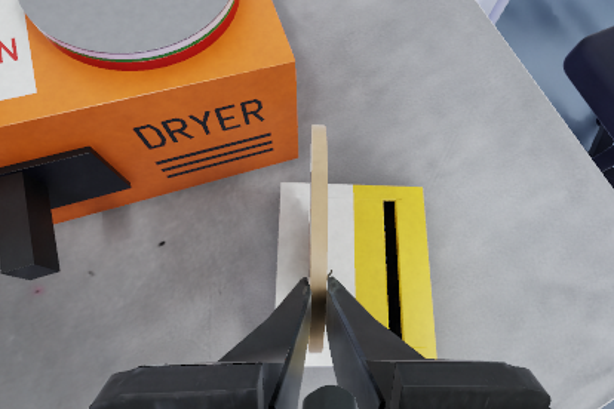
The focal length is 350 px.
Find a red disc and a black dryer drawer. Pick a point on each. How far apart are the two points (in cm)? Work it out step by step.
Red disc: pixel (199, 45), depth ~ 18.3 cm
Black dryer drawer: pixel (18, 242), depth ~ 18.0 cm
Gap in the image plane ~ 14.0 cm
Depth gap = 18.3 - 18.0 = 0.3 cm
Total distance = sqrt(gap in the image plane**2 + depth gap**2) = sqrt(14.0**2 + 0.3**2) = 14.0 cm
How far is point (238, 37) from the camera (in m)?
0.192
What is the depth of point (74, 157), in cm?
19.4
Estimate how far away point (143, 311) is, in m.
0.247
